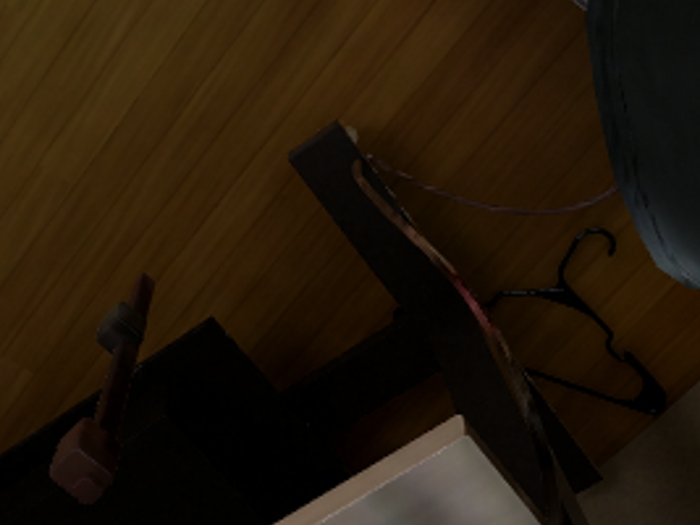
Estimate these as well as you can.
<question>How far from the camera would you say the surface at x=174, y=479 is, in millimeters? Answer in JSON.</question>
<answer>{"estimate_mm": 1243}</answer>
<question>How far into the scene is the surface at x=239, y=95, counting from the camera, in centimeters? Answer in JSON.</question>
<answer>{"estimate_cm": 128.8}</answer>
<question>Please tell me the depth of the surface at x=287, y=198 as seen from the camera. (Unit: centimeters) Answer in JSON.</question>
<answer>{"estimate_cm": 135.1}</answer>
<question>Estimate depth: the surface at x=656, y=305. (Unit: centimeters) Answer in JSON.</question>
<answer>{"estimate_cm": 147.0}</answer>
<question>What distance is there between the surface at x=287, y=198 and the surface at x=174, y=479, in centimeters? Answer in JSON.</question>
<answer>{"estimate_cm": 39.5}</answer>
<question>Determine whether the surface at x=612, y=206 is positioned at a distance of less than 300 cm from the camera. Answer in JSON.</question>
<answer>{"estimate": true}</answer>
